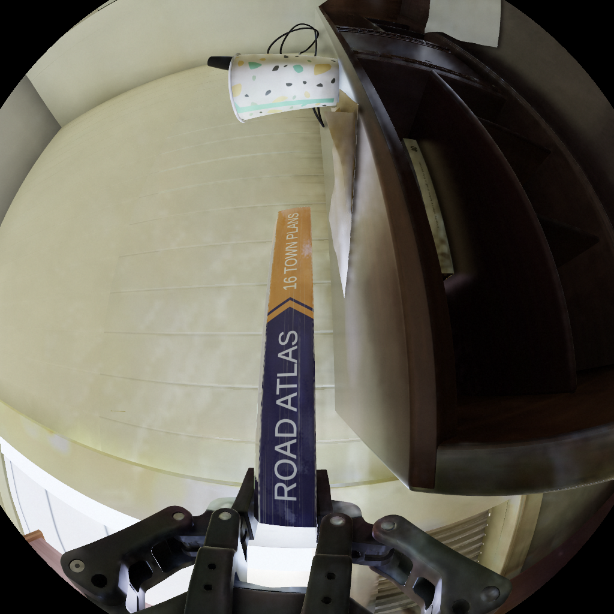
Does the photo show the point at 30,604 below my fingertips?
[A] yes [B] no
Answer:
A
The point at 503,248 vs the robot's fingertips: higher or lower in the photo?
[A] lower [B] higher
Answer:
B
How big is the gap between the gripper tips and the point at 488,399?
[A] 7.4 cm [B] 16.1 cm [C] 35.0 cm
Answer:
B
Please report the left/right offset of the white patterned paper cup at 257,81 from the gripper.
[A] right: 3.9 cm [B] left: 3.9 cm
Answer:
B
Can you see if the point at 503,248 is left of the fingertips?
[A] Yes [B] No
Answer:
B
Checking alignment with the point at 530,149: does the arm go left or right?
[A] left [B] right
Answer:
B
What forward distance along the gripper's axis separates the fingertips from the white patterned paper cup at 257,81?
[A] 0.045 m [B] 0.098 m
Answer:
A
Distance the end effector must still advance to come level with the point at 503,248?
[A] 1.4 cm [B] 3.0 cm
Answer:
B
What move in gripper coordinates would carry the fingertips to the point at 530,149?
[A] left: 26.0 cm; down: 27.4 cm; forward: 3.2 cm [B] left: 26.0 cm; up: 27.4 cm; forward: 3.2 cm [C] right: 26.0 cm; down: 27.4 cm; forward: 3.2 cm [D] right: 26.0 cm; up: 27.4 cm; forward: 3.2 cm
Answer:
D
